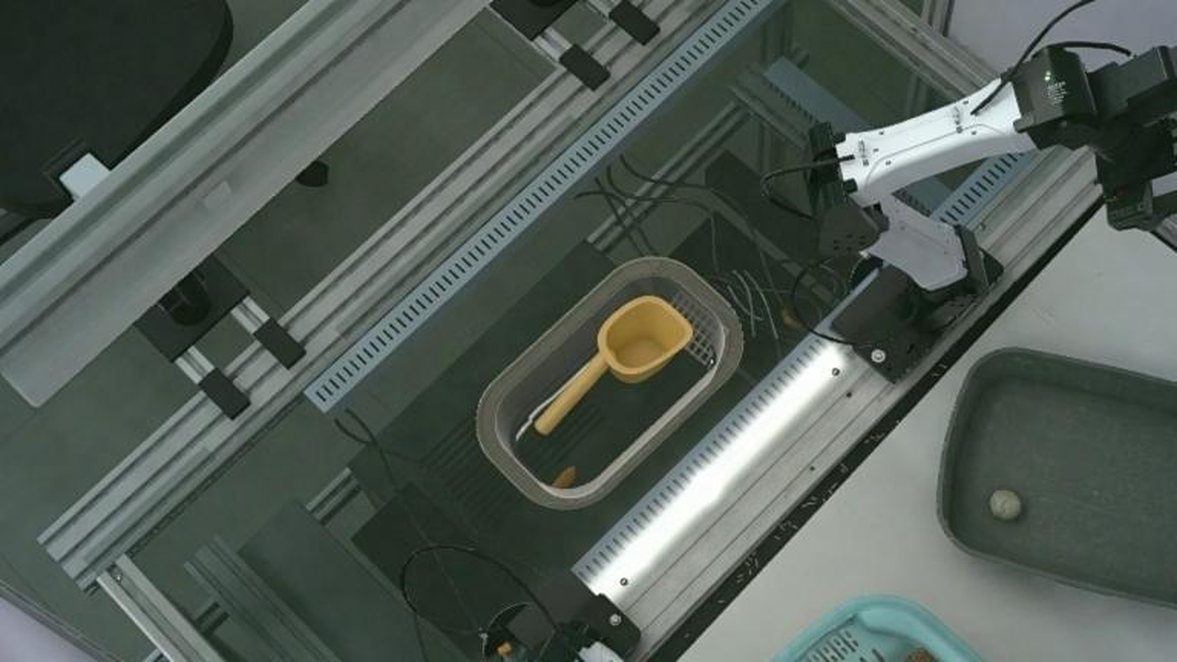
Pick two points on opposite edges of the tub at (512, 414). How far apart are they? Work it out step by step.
Real size ≈ 32.5 cm
Opposite edges: (507, 478), (709, 286)
Size in the image = √((709 - 507)² + (478 - 286)²) = 279 px
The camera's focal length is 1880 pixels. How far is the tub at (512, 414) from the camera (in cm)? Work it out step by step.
Distance from the camera = focal length · real size / size in the image = 1880 · 32.5 / 279 = 219.0 cm
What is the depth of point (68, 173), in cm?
209.7
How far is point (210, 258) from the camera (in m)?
2.331
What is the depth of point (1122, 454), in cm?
215.9
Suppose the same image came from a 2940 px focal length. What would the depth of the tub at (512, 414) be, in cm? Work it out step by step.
Distance from the camera = focal length · real size / size in the image = 2940 · 32.5 / 279 = 342.5 cm
